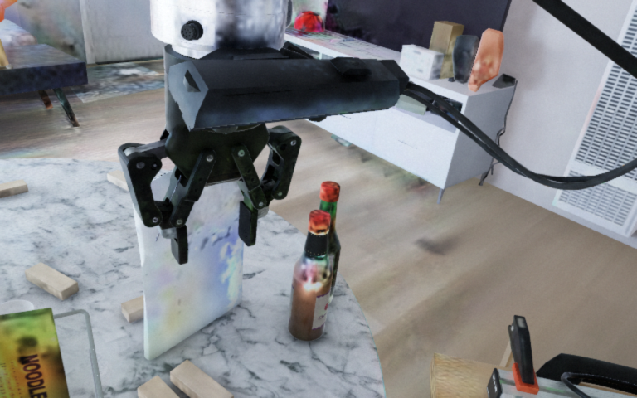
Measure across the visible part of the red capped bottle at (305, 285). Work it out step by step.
Actual size: about 4.9 cm
Edges: (291, 284), (330, 289)
Size in the image = sqrt((330 - 291)^2 + (289 - 284)^2) = 39 px
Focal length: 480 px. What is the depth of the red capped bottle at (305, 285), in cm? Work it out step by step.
Depth = focal length * actual size / size in the image = 480 * 4.9 / 39 = 60.3 cm
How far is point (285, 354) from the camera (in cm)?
58.9
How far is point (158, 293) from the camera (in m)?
0.52
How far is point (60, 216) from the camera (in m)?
0.80
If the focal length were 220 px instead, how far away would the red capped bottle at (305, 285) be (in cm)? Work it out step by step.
Depth = focal length * actual size / size in the image = 220 * 4.9 / 39 = 27.6 cm
